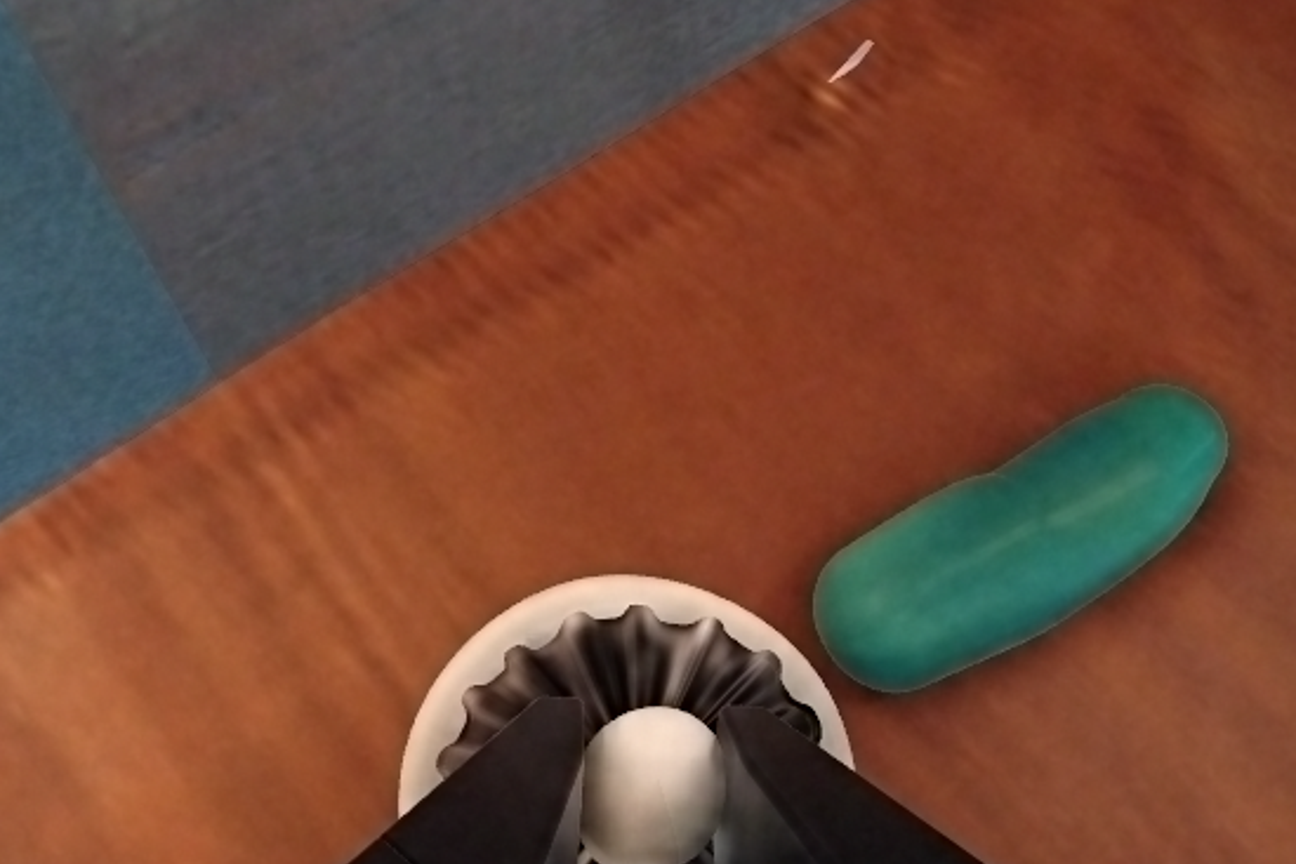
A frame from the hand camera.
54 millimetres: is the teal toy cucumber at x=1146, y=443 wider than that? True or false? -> false
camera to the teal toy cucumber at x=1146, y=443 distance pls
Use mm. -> 176 millimetres
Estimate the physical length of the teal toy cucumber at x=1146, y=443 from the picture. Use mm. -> 69 millimetres
